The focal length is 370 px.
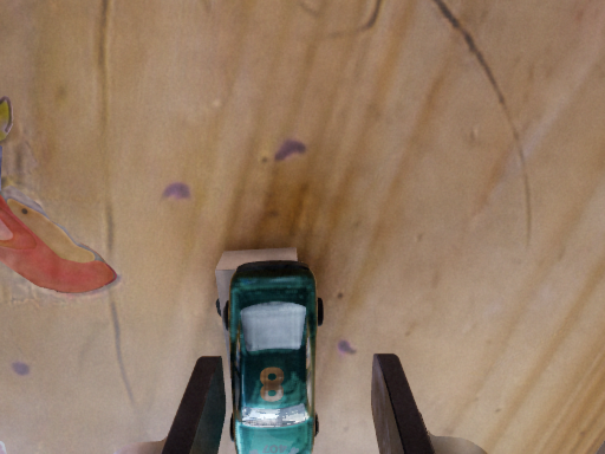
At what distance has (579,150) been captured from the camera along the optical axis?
0.117m

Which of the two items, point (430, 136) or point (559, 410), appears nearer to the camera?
point (430, 136)

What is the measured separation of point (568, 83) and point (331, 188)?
0.077 metres

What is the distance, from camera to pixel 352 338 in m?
0.138

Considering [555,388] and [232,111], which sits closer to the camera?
[232,111]

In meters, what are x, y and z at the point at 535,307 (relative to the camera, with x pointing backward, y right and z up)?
(-0.135, 0.085, -0.029)

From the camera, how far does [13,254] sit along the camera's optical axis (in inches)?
4.89

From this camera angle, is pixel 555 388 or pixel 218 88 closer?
pixel 218 88

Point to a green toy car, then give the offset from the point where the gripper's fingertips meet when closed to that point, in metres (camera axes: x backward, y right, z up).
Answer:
(271, 368), offset (0.015, -0.008, 0.009)

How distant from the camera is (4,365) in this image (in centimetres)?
13.9

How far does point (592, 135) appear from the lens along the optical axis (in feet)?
0.379

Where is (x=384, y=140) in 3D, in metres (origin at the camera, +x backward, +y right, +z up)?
(-0.115, 0.025, 0.027)

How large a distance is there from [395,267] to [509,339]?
5.5 cm

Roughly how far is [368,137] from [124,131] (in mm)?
74

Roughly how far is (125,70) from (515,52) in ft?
0.369

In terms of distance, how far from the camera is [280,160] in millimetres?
116

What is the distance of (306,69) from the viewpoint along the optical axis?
0.108 meters

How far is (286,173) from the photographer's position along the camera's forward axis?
11.7 centimetres
